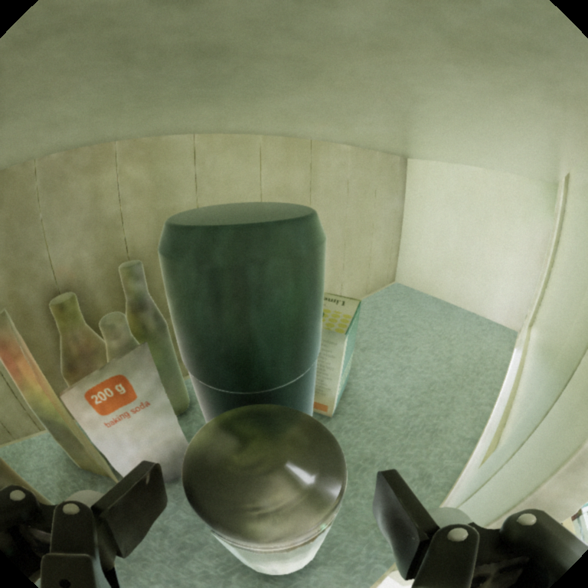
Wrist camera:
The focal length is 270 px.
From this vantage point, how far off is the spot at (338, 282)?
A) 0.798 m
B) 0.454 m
B
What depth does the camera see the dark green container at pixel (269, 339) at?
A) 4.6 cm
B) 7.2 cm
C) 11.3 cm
C
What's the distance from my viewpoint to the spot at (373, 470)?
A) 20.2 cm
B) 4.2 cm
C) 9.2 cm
A
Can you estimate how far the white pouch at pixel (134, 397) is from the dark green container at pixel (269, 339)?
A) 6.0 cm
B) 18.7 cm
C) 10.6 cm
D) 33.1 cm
C
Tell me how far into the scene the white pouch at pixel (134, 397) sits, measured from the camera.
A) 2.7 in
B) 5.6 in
B
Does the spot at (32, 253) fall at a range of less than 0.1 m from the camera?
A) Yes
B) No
B
